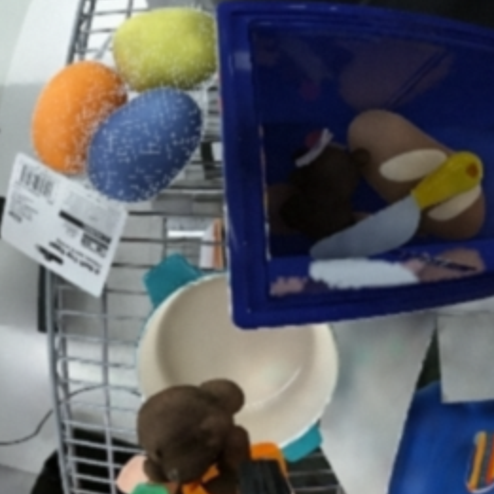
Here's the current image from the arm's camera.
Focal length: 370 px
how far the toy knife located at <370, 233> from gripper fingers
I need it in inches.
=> The toy knife located at <370, 233> is 6.2 in away.
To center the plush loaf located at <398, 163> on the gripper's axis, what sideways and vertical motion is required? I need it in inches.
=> To center the plush loaf located at <398, 163> on the tool axis, the gripper moves 4.0 in to the right and 5.7 in up.
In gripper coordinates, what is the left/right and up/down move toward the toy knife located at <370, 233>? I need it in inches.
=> Aligning the claw with the toy knife located at <370, 233> in the end effector's frame takes 3.2 in to the right and 3.9 in up.
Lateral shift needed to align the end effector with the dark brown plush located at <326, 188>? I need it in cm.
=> 5.2 cm to the right to line up with the dark brown plush located at <326, 188>.
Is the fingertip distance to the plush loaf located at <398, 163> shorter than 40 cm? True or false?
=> True
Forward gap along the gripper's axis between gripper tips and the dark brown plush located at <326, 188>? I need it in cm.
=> 9.6 cm in the pointing direction.
